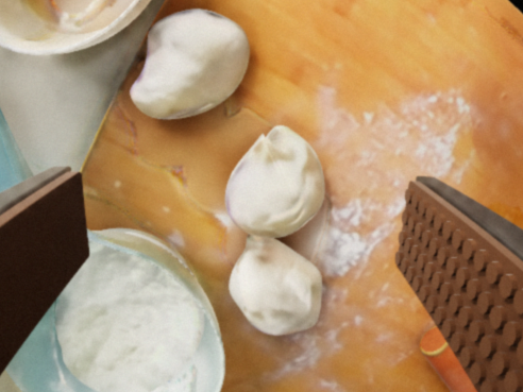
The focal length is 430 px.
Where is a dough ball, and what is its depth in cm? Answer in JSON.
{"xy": [286, 277], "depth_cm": 27.7}
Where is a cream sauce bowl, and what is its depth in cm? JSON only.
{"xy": [87, 5], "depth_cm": 24.1}
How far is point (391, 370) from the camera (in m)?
0.338
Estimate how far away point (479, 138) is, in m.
0.264
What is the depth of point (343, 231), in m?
0.294
